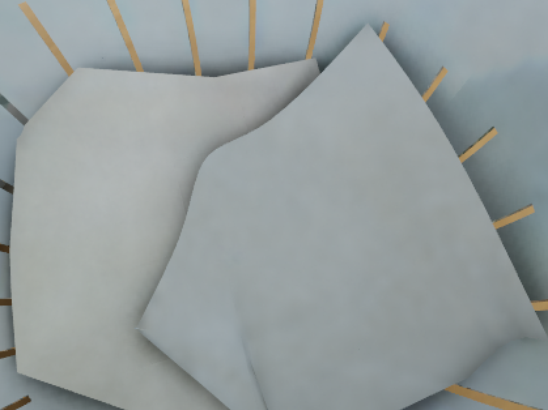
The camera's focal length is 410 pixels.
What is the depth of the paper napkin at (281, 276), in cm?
14.3
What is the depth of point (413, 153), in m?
0.135
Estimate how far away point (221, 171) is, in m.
0.170
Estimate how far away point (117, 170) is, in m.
0.173
